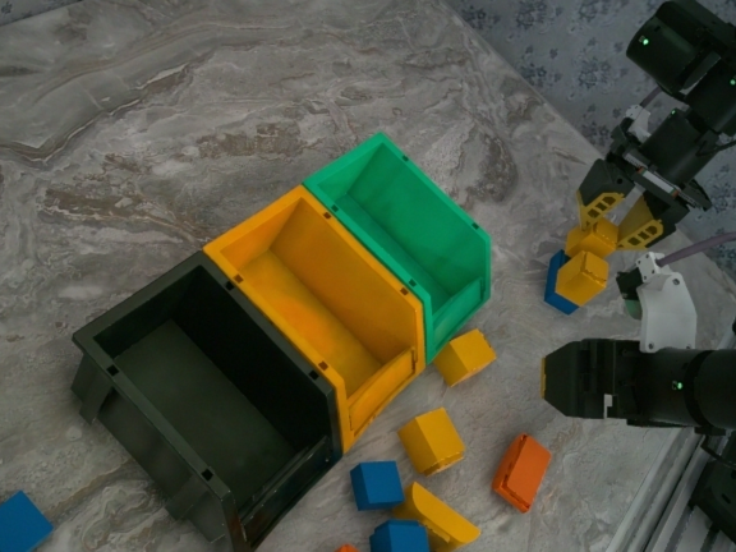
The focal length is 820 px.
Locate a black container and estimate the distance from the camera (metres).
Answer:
[247, 452], 0.610 metres

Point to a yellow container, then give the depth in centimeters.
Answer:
(307, 245), 69.4 centimeters

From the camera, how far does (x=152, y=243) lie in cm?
67.3

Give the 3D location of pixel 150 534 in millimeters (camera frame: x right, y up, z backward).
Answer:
(-147, -174, -549)

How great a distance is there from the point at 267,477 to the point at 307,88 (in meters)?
0.43

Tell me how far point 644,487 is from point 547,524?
154 millimetres

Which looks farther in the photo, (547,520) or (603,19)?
(603,19)

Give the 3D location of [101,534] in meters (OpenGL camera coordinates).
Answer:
(-0.175, -0.170, -0.534)

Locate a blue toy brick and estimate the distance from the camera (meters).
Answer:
(376, 478), 0.626 meters

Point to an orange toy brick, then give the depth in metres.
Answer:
[513, 484], 0.684 metres

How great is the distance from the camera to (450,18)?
1.07 m

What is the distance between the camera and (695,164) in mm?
779

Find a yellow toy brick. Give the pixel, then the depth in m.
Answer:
[451, 358], 0.727 m

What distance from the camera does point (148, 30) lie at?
80.2 cm

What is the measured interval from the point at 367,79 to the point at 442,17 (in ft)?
0.67

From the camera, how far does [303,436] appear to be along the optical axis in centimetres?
61.6

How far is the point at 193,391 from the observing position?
2.020 ft

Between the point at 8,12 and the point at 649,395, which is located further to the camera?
the point at 8,12

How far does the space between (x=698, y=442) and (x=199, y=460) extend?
0.60m

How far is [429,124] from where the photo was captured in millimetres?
930

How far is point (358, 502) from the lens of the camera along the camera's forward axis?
62.6cm

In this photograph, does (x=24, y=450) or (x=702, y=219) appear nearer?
(x=24, y=450)

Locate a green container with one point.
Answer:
(369,180)
